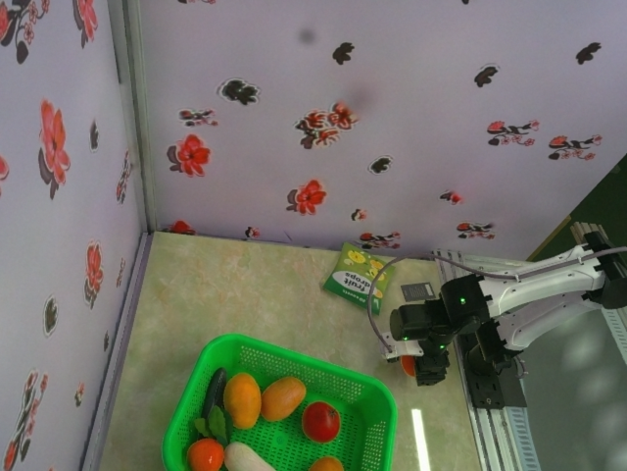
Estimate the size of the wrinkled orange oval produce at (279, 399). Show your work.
True span ≈ 9.3 cm
Opposite edges: (263, 416), (299, 380)
Span in the image = √((299 - 263)² + (416 - 380)²) = 51 px
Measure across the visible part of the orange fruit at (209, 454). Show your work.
True span ≈ 5.9 cm
Opposite edges: (187, 454), (223, 454)
Span in the image = 223 - 187 = 36 px
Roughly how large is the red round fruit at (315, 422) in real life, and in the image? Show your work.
True span ≈ 7.0 cm
Opposite edges: (301, 422), (339, 422)
Span in the image = 339 - 301 = 38 px
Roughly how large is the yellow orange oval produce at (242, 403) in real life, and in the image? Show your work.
True span ≈ 9.6 cm
Opposite edges: (242, 372), (242, 428)
Span in the image = 428 - 372 = 56 px
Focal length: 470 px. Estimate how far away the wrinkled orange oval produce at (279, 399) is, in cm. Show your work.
Depth = focal length × true span / span in the image = 470 × 9.3 / 51 = 85.7 cm
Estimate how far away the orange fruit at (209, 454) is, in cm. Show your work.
Depth = focal length × true span / span in the image = 470 × 5.9 / 36 = 77.0 cm
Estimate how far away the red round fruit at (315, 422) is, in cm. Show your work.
Depth = focal length × true span / span in the image = 470 × 7.0 / 38 = 86.6 cm
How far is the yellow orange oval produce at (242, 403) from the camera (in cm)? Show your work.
Depth = focal length × true span / span in the image = 470 × 9.6 / 56 = 80.6 cm
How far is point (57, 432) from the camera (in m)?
0.680
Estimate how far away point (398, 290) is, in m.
1.146
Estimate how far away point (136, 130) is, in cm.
89.0
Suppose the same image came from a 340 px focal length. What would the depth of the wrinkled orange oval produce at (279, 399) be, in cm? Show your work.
Depth = focal length × true span / span in the image = 340 × 9.3 / 51 = 62.0 cm
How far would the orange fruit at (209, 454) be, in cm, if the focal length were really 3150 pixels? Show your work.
Depth = focal length × true span / span in the image = 3150 × 5.9 / 36 = 516.2 cm
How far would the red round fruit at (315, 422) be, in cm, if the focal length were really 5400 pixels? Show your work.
Depth = focal length × true span / span in the image = 5400 × 7.0 / 38 = 994.7 cm
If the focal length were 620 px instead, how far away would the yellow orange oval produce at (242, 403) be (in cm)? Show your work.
Depth = focal length × true span / span in the image = 620 × 9.6 / 56 = 106.3 cm
